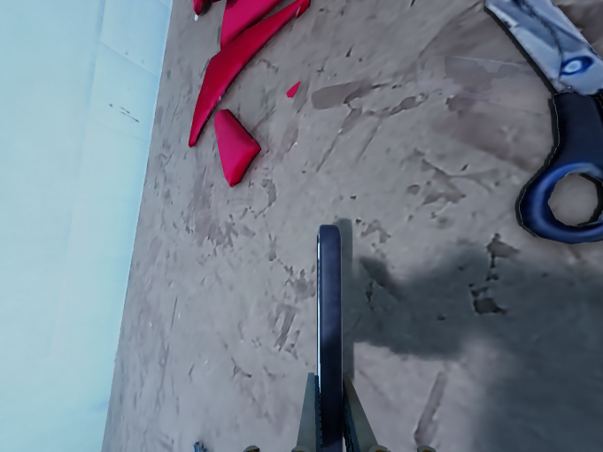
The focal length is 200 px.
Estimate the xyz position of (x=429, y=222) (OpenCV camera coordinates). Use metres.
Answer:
(0.112, -0.002, 0.165)

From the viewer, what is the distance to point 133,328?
2.112ft

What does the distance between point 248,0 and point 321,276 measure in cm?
48.6

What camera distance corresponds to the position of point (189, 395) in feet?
1.277

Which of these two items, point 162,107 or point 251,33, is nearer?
point 251,33

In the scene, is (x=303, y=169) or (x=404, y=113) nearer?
(x=404, y=113)

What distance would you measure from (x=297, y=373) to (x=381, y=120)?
301 mm

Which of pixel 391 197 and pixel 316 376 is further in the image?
pixel 391 197

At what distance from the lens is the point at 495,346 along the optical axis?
12.9cm

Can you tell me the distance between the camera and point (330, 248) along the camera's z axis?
0.362 ft

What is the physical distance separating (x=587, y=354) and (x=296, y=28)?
1.454 ft

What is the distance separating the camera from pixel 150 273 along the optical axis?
59.1 cm

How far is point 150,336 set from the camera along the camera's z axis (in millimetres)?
549

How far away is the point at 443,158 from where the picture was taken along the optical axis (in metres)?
0.165

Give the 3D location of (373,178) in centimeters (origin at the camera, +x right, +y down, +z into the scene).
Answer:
(7.6, -4.8, 20.2)

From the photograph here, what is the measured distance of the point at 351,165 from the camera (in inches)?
8.63

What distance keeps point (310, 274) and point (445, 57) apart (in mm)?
243
